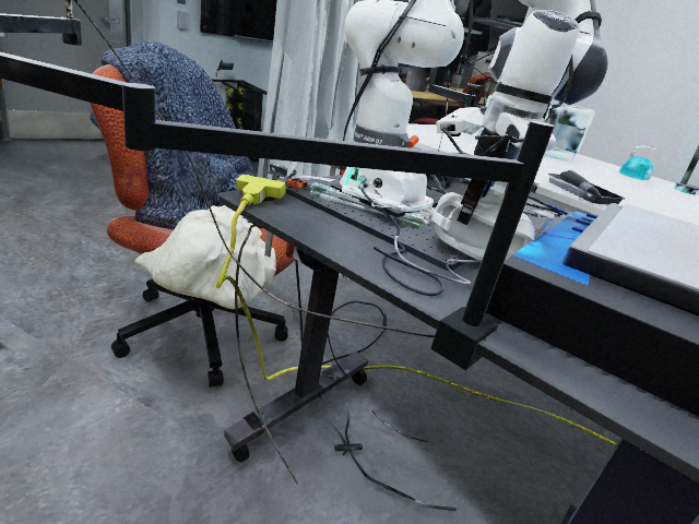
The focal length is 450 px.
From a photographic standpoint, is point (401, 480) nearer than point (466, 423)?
Yes

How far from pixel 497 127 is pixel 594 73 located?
17.8cm

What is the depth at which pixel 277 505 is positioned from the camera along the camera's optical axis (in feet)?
3.840

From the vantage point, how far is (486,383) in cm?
180.0

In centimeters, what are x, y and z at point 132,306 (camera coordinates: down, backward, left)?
(18.2, -180.9, 89.4)

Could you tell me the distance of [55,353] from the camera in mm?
1493

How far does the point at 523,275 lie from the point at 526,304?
4.3 cm

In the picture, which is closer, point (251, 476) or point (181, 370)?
point (251, 476)

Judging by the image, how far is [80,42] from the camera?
2.620 ft

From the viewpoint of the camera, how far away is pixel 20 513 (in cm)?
101.8

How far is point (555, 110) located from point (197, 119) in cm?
147.1

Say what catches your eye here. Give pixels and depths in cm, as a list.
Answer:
- laptop (673, 248): 75.5 cm
- yellow power outlet block (272, 189): 98.0 cm
- toy kettle (646, 166): 189.3 cm

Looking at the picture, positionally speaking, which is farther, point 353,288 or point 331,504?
point 353,288

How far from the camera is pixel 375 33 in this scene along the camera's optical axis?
2.982 ft

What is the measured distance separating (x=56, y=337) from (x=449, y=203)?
4.829ft

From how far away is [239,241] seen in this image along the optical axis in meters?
1.279

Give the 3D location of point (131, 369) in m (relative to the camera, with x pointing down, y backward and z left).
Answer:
(0.366, -1.495, 0.743)

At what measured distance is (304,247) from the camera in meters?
0.833
